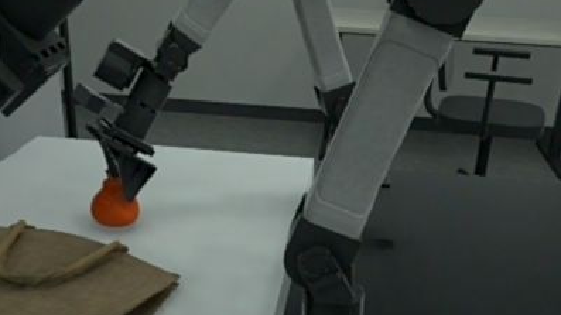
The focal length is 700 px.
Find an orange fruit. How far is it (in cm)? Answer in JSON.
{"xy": [112, 201], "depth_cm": 118.9}
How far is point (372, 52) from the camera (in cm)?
58.9
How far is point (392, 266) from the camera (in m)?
0.97
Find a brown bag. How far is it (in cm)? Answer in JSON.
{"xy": [99, 297], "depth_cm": 91.8}
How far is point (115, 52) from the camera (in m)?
1.11
